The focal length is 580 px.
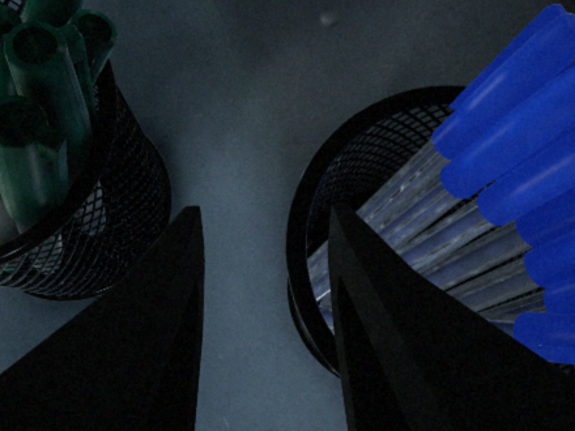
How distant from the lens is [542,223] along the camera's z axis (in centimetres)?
15.0

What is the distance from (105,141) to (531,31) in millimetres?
106

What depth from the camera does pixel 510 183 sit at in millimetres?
143

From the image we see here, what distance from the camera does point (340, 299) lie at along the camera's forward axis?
4.30 inches

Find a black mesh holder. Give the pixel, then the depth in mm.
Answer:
[305, 209], 145 mm

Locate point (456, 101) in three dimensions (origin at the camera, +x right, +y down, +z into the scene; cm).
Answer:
(4.4, -3.0, 15.2)

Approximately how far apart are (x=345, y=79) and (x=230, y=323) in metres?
0.118

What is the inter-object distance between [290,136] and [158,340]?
188 mm

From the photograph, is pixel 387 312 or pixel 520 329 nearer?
pixel 387 312

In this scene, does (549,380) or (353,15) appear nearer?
(549,380)

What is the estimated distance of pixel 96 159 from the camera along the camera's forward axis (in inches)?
5.76

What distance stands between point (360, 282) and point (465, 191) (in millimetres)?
74

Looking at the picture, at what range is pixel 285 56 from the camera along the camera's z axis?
10.32 inches

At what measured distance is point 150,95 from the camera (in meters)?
0.257

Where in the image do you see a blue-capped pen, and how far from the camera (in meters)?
(484,257), 0.167 meters

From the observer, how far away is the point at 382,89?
25.9cm

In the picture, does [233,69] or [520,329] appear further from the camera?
[233,69]

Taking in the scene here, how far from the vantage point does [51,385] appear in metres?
0.059

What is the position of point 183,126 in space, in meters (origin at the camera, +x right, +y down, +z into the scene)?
(-0.046, -0.039, 0.254)
